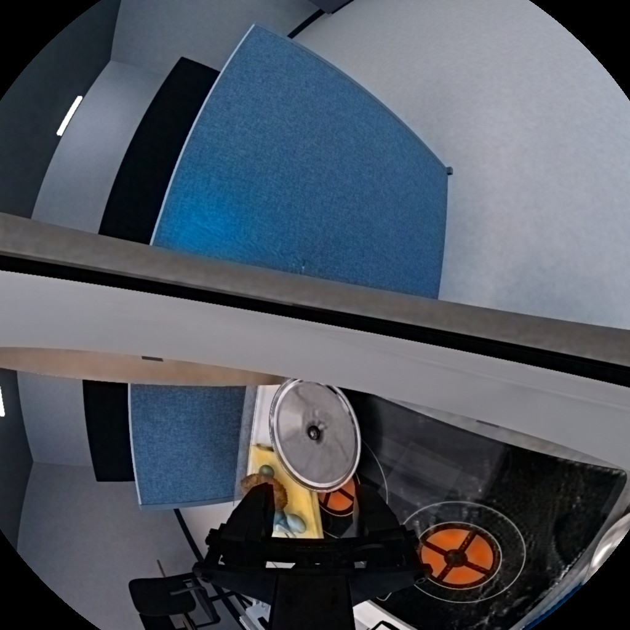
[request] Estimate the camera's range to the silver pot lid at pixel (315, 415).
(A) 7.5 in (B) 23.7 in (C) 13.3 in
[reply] A
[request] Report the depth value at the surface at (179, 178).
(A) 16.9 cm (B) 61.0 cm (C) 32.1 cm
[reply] C
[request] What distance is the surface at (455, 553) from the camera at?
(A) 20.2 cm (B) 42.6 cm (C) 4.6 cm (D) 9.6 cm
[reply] D
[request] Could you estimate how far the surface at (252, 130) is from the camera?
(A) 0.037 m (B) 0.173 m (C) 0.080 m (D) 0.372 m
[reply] D
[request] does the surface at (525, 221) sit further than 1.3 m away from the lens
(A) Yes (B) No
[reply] B
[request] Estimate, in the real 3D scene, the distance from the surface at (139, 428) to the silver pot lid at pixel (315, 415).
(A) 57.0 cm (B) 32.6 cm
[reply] B
